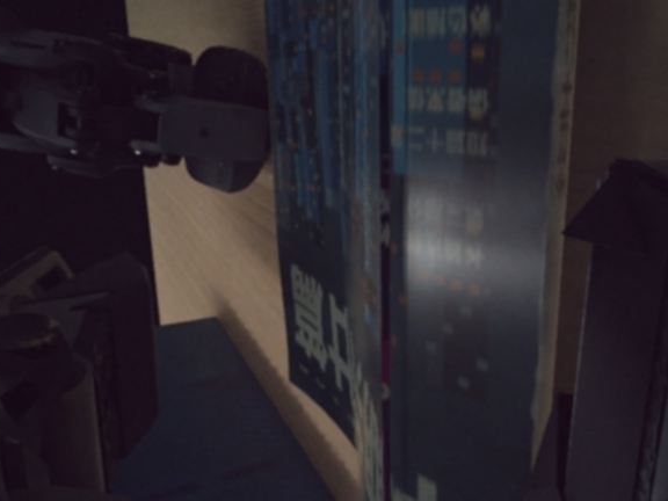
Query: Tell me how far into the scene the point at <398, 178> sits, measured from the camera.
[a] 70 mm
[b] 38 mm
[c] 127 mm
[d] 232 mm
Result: [c] 127 mm
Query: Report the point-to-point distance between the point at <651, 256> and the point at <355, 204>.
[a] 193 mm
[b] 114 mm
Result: [b] 114 mm
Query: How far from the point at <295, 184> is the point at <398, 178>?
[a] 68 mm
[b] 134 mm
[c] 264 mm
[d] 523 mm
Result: [b] 134 mm
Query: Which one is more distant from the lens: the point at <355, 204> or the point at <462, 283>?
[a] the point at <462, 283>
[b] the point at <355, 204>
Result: [b] the point at <355, 204>
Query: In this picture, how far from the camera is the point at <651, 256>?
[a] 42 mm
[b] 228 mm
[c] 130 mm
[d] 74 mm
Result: [d] 74 mm
